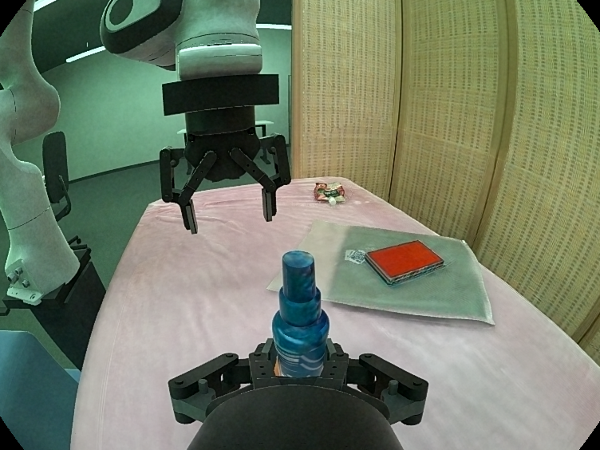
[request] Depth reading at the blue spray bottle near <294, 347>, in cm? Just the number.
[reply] 14.9
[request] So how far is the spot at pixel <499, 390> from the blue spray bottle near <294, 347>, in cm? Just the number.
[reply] 27.1
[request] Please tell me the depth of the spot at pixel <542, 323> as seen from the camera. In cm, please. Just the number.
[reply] 24.1
